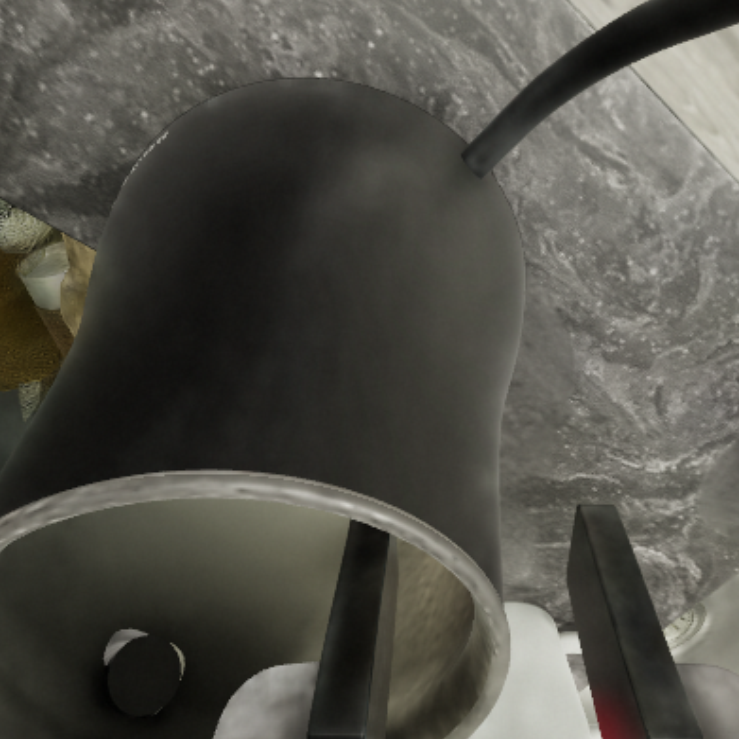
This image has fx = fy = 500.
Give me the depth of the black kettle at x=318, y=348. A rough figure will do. Approx. 8 cm
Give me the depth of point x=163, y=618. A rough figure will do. Approx. 13 cm
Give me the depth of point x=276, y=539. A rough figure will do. Approx. 17 cm
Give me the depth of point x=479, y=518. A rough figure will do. Approx. 8 cm
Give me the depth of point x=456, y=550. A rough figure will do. Approx. 7 cm
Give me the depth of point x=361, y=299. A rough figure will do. Approx. 9 cm
